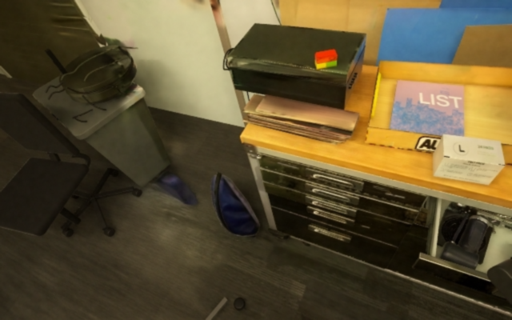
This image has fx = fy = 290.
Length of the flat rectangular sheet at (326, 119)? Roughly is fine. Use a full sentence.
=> Measured along its longest side, the flat rectangular sheet at (326, 119) is about 0.3 m.
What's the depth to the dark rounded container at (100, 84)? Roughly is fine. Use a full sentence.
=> In camera coordinates, the dark rounded container at (100, 84) has a depth of 1.7 m.
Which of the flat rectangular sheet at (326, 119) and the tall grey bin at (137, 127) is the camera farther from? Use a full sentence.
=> Of the flat rectangular sheet at (326, 119) and the tall grey bin at (137, 127), the one sitting further away is the tall grey bin.
